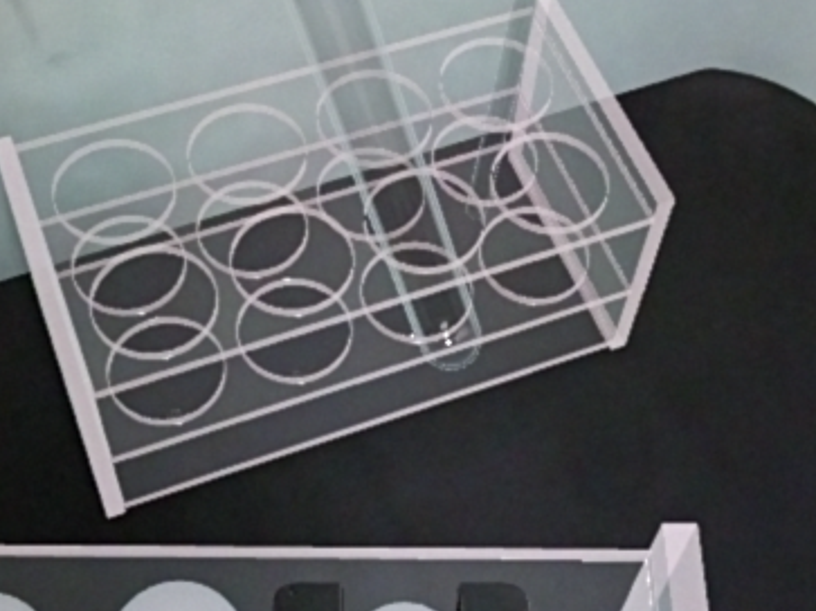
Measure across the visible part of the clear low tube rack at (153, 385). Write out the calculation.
Physical size ≈ 15.6 cm
Edges: (49, 329), (640, 143)
Size in the image = √((640 − 49)² + (329 − 143)²) = 620 px
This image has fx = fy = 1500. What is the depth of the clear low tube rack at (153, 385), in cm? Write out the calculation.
Depth = focal length × physical size / size in the image = 1500 × 15.6 / 620 = 37.7 cm
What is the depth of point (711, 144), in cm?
48.6
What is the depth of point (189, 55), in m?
0.394
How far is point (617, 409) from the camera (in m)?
0.432
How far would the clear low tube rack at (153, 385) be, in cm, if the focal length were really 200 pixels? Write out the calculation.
Depth = focal length × physical size / size in the image = 200 × 15.6 / 620 = 5.0 cm
